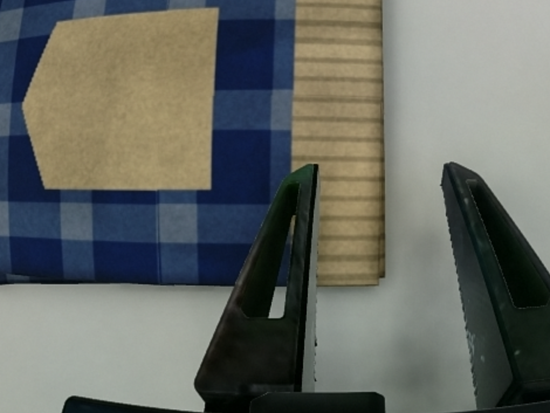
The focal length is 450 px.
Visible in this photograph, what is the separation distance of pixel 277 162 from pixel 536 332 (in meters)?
0.106

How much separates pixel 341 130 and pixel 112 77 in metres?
0.087

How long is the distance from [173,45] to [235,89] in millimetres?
29

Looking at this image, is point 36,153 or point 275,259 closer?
point 275,259

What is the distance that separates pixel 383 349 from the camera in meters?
0.168

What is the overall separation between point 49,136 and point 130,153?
3.6 cm

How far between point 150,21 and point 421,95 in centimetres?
10.7

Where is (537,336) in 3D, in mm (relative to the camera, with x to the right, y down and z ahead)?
(45, 23, 67)

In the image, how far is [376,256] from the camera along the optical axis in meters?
0.156

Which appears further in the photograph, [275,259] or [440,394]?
[440,394]

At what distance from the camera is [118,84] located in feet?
0.512

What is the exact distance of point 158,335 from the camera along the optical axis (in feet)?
0.562

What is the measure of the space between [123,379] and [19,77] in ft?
0.426

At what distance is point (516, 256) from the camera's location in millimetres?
89

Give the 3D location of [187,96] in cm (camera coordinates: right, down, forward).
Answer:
(-3.2, -3.9, 15.5)

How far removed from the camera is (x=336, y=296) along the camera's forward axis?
6.58 inches

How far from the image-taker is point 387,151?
6.41 inches

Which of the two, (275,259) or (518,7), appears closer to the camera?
(275,259)

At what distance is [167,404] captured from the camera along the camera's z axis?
0.568 ft

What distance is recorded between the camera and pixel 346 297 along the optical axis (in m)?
0.167

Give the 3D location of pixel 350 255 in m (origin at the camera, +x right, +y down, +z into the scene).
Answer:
(0.027, 0.017, 0.157)
